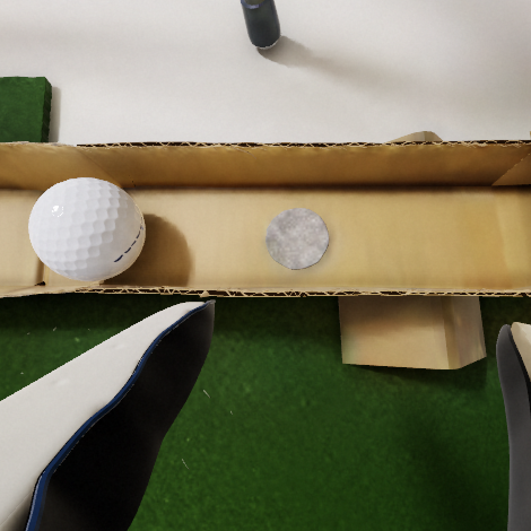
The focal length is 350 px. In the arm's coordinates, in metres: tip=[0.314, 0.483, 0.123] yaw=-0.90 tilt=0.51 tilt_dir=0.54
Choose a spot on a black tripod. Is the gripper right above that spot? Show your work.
Black tripod: pixel (255, 15)
Going straight down, the gripper lands at: (261, 318)
Offset right in the picture: about -0.005 m
Offset up in the picture: about 0.160 m
Picture right, in the arm's axes = (cos(yaw), sin(yaw)) = (cos(-0.90), sin(-0.90)) = (0.622, -0.783)
Picture up, in the arm's axes = (-sin(yaw), cos(yaw)) = (0.783, 0.622)
Move = offset right * picture right + offset up * picture up = -0.005 * (0.622, -0.783) + 0.160 * (0.783, 0.622) = (0.122, 0.103) m
Goal = tip + move = (0.314, 0.483) + (0.122, 0.103) = (0.436, 0.586) m
Length of the move = sqrt(0.122^2 + 0.103^2) = 0.160 m
Lined up (within 0.02 m)? 0.160 >= 0.02, so no
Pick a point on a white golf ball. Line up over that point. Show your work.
White golf ball: pixel (72, 233)
Going straight down, the gripper lands at: (261, 318)
Offset right in the picture: about -0.070 m
Offset up in the picture: about 0.030 m
Picture right, in the arm's axes = (cos(yaw), sin(yaw)) = (cos(-0.90), sin(-0.90)) = (0.622, -0.783)
Picture up, in the arm's axes = (-sin(yaw), cos(yaw)) = (0.783, 0.622)
Move = offset right * picture right + offset up * picture up = -0.070 * (0.622, -0.783) + 0.030 * (0.783, 0.622) = (-0.020, 0.073) m
Goal = tip + move = (0.314, 0.483) + (-0.020, 0.073) = (0.294, 0.556) m
Length of the move = sqrt((-0.020)^2 + 0.073^2) = 0.076 m
Lined up to begin with (within 0.02 m)? 0.076 >= 0.02, so no
